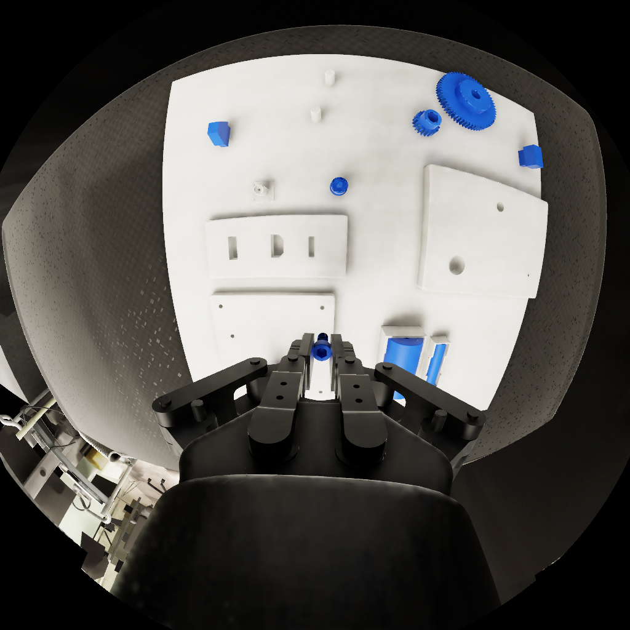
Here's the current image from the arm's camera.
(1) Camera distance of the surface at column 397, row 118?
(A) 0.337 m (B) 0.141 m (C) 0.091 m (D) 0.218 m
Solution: (B) 0.141 m
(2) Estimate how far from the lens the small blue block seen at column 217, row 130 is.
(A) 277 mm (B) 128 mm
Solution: (B) 128 mm
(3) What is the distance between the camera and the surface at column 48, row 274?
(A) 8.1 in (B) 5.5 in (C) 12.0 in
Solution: (A) 8.1 in
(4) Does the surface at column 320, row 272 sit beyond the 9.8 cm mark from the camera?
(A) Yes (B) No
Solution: (A) Yes
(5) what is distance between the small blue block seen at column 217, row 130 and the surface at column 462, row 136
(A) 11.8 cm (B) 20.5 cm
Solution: (B) 20.5 cm
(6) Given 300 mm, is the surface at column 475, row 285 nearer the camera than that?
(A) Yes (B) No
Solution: (A) Yes
